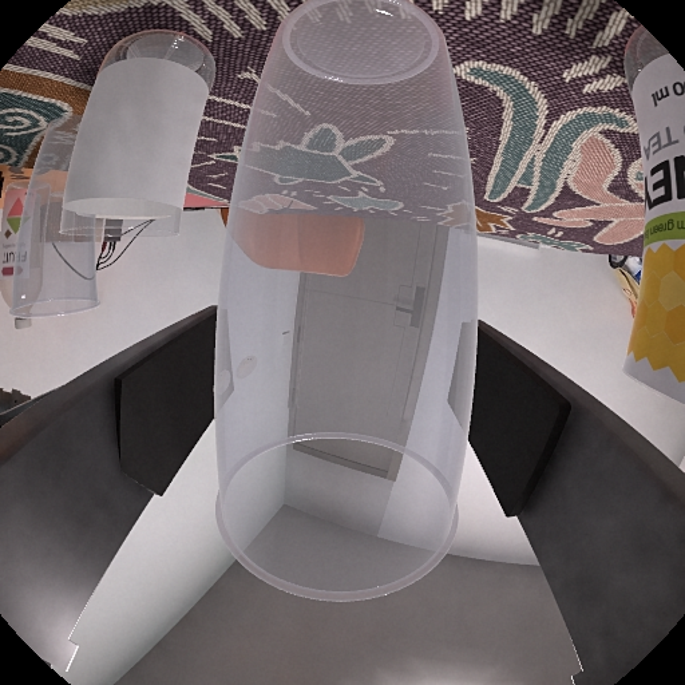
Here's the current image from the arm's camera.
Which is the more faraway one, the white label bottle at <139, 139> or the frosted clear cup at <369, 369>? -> white label bottle
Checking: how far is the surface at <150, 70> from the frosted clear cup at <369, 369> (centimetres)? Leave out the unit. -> 13.6
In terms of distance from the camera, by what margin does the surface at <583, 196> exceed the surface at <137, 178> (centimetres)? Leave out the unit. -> 9.1
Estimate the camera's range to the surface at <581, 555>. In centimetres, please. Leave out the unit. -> 2.8
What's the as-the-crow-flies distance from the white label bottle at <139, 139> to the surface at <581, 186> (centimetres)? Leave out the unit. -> 27.7
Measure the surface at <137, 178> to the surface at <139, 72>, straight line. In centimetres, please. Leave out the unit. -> 4.7
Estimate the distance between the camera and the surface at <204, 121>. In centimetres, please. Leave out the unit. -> 16.1
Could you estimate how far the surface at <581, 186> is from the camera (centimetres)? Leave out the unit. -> 15.9
